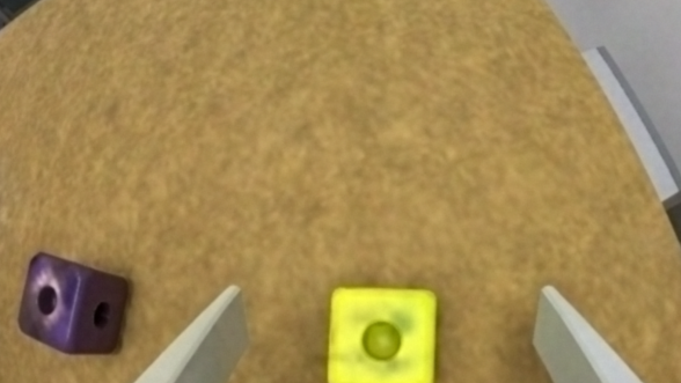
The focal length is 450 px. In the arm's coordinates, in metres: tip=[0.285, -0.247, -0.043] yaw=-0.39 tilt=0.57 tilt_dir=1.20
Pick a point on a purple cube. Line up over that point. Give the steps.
Purple cube: pixel (86, 308)
Going straight down, the gripper lands at: (392, 319)
Error right in the picture ≈ -0.118 m
Error up in the picture ≈ 0.001 m
Picture right, in the arm's axes = (cos(yaw), sin(yaw)) = (cos(-0.39), sin(-0.39)) = (0.925, -0.380)
Picture up, in the arm's axes = (-sin(yaw), cos(yaw)) = (0.380, 0.925)
Move = error right × picture right + error up × picture up = -0.118 × (0.925, -0.380) + 0.001 × (0.380, 0.925) = (-0.109, 0.046) m
Target = tip + move = (0.285, -0.247) + (-0.109, 0.046) = (0.176, -0.201) m
Length of the move = √((-0.109)² + 0.046²) = 0.118 m
Lined up to begin with (within 0.02 m)? 0.118 ≥ 0.02, so no
